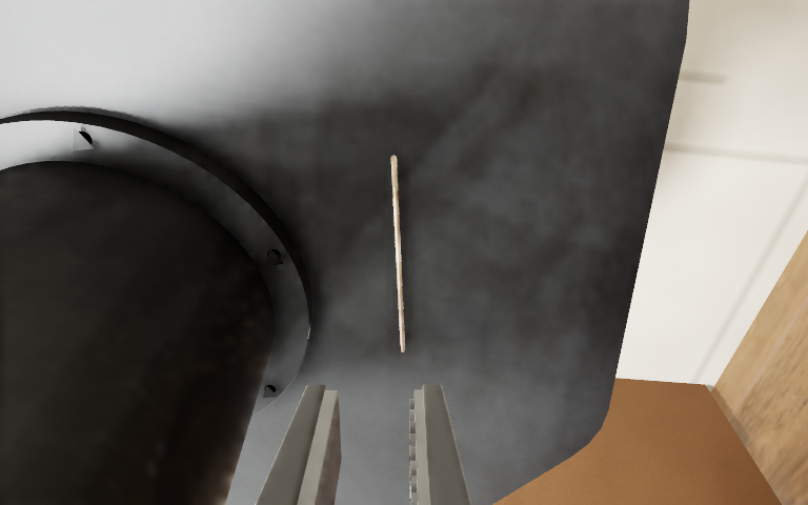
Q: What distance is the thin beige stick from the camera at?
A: 261 mm
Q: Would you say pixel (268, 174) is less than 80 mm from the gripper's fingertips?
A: No
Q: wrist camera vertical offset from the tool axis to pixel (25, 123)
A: Up 59 mm
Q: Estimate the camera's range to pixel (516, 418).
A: 323 mm
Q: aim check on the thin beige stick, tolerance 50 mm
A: Yes
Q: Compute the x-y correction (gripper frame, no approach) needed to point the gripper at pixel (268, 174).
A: Left 53 mm, up 35 mm
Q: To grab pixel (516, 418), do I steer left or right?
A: Right
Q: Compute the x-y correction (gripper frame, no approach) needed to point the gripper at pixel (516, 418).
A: Right 75 mm, down 121 mm
